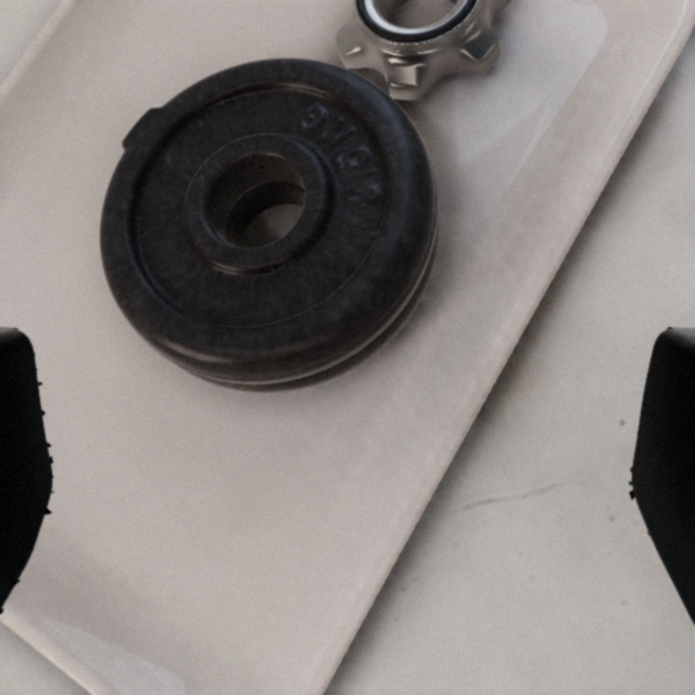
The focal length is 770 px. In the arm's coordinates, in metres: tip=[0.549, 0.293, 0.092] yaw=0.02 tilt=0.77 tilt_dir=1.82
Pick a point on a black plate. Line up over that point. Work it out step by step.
Black plate: pixel (344, 139)
Spot straight below the gripper: (441, 508)
Gap right in the picture ≈ -0.019 m
Gap up in the picture ≈ 0.093 m
Picture right, in the arm's axes = (cos(yaw), sin(yaw)) = (cos(0.02), sin(0.02)) = (1.000, 0.020)
Picture up, in the arm's axes = (-sin(yaw), cos(yaw)) = (-0.020, 1.000)
Move = gap right * picture right + gap up * picture up = -0.019 * (1.000, 0.020) + 0.093 * (-0.020, 1.000) = (-0.021, 0.093) m
New position = tip + move = (0.549, 0.293) + (-0.021, 0.093) = (0.528, 0.386) m
Length of the move = sqrt((-0.021)^2 + 0.093^2) = 0.095 m
Lined up already (within 0.02 m)? 0.095 >= 0.02, so no
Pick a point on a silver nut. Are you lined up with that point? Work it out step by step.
Silver nut: pixel (425, 64)
Spot straight below the gripper: (441, 508)
Gap right in the picture ≈ 0.001 m
Gap up in the picture ≈ 0.127 m
Picture right, in the arm's axes = (cos(yaw), sin(yaw)) = (cos(0.02), sin(0.02)) = (1.000, 0.020)
Picture up, in the arm's axes = (-sin(yaw), cos(yaw)) = (-0.020, 1.000)
Move = gap right * picture right + gap up * picture up = 0.001 * (1.000, 0.020) + 0.127 * (-0.020, 1.000) = (-0.002, 0.127) m
New position = tip + move = (0.549, 0.293) + (-0.002, 0.127) = (0.547, 0.420) m
Length of the move = sqrt((-0.002)^2 + 0.127^2) = 0.127 m
Lined up (within 0.02 m)? 0.127 >= 0.02, so no
